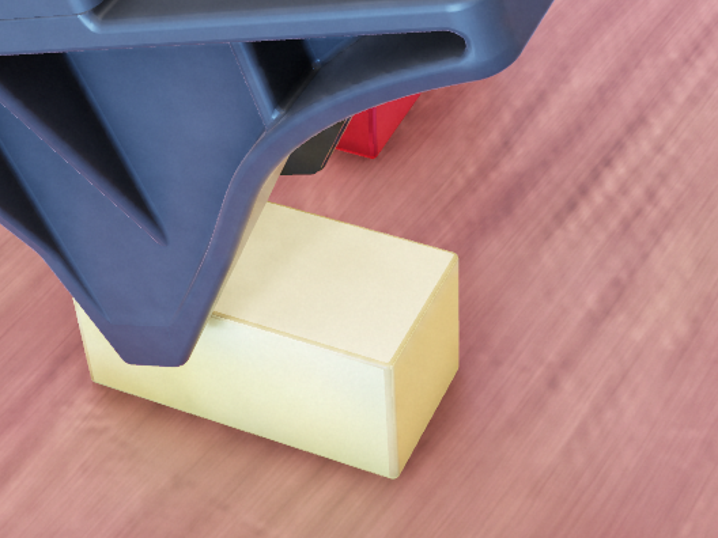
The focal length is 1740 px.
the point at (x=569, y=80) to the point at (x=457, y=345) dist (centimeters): 9.0
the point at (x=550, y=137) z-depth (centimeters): 36.2
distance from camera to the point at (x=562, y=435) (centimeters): 30.4
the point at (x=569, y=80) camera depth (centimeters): 37.6
